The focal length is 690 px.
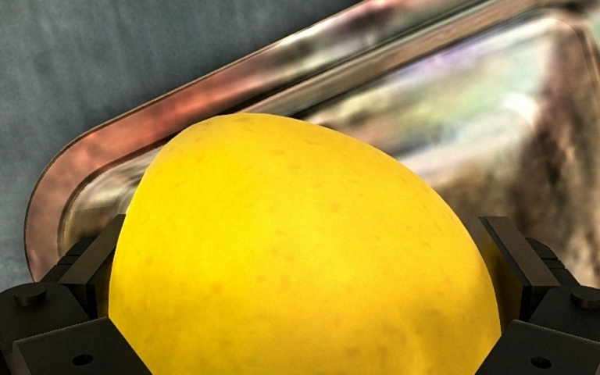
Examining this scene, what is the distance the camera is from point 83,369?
8.1 centimetres

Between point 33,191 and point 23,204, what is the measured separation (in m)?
0.023

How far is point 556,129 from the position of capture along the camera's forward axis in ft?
0.613

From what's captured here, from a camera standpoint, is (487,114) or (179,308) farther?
(487,114)

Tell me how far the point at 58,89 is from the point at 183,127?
0.136 ft

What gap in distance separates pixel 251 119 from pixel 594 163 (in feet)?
0.355

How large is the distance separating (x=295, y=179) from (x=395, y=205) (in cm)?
1.8

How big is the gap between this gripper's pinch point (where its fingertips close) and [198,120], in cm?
4.4

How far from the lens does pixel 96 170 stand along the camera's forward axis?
0.577 ft

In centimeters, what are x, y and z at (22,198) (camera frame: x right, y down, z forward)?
(-8.0, 0.3, 19.8)

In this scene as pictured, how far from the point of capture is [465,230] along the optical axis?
13.5cm

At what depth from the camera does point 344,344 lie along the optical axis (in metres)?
0.103

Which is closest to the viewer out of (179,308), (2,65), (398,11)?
(179,308)

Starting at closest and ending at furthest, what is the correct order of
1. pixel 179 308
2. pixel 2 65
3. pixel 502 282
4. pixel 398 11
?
pixel 179 308 < pixel 502 282 < pixel 398 11 < pixel 2 65

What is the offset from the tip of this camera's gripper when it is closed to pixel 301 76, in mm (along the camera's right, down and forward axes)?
(-2, -42, 11)

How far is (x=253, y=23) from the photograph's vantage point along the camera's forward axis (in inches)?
7.10

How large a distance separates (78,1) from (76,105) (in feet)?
0.092

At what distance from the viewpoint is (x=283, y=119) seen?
0.442 feet

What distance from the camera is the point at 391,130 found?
188 mm

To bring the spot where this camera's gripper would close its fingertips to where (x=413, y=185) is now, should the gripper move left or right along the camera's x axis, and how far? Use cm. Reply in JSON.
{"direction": "right", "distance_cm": 1.9}

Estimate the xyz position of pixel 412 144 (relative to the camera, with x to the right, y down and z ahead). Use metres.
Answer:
(0.031, -0.012, 0.188)

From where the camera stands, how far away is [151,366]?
10.6 cm

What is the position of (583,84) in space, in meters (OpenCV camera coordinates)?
(0.075, -0.027, 0.183)

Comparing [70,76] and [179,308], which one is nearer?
[179,308]

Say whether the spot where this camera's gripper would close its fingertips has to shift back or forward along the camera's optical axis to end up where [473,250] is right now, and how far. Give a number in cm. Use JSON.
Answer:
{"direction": "back", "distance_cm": 2.6}

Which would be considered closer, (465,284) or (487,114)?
(465,284)

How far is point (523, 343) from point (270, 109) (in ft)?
0.346
